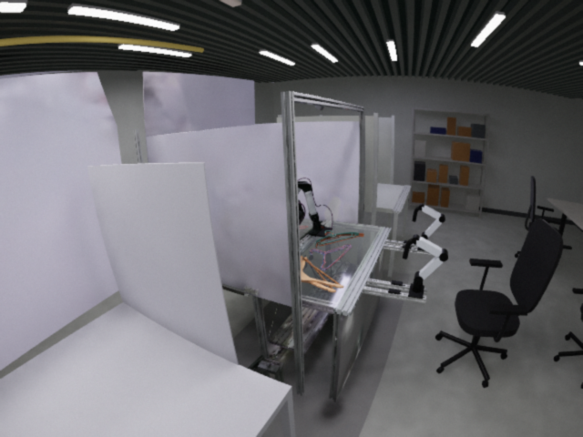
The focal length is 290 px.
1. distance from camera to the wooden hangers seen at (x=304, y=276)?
5.2 feet.
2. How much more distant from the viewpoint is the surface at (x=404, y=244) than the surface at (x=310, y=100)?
2.5 feet.
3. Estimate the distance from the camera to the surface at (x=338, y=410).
4.9 feet.
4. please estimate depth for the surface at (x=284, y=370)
6.1 feet.
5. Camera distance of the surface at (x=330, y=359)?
6.3 feet.
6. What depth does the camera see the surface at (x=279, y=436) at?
4.4 feet.
